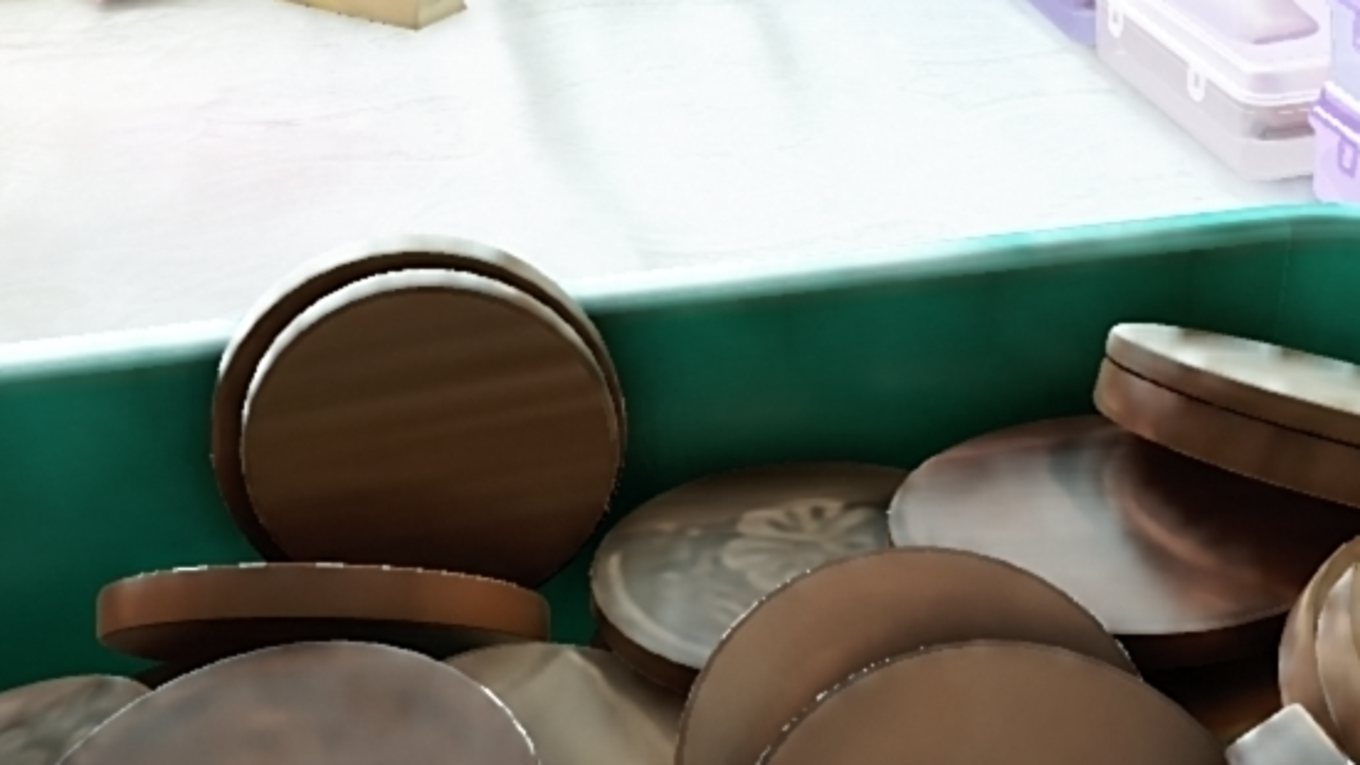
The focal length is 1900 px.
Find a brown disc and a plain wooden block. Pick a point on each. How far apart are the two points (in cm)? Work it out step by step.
Brown disc: at (472, 366), depth: about 32.7 cm
Plain wooden block: at (428, 3), depth: about 83.3 cm
Offset across the image: about 25.5 cm
Depth offset = 83.3 - 32.7 = 50.6 cm
Total distance = sqrt(offset across the image^2 + depth offset^2) = sqrt(25.5^2 + 50.6^2) = 56.7 cm
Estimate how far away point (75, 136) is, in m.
0.750
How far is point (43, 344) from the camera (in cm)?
34.2
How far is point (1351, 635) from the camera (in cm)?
24.9
